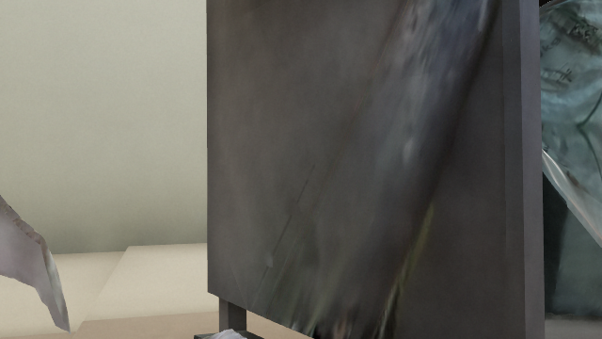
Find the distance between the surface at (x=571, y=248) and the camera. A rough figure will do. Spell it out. twenty-one inches
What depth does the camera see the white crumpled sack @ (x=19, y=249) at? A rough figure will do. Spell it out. thirteen inches
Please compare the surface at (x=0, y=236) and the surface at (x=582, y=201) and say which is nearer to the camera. the surface at (x=0, y=236)
